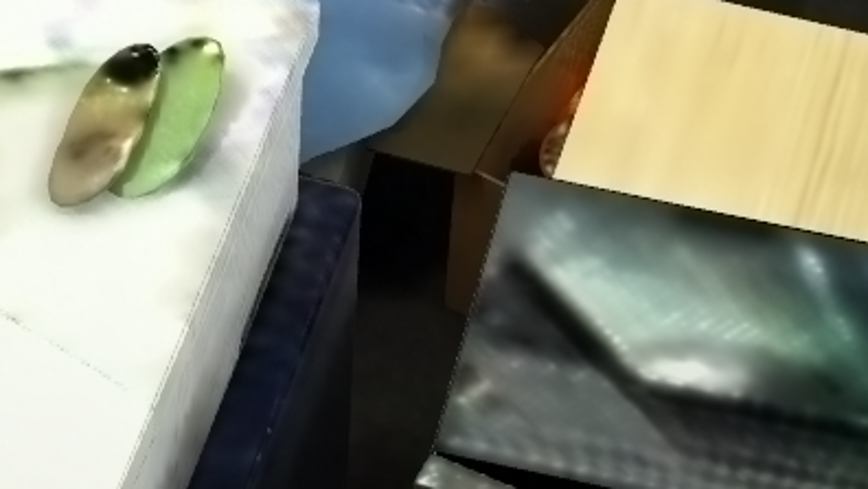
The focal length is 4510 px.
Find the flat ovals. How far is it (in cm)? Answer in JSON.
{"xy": [143, 106], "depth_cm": 340.3}
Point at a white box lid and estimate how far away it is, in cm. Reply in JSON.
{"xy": [14, 343], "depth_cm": 327.6}
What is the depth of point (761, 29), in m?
3.75
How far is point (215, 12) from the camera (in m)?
3.51
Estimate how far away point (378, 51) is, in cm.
456.1
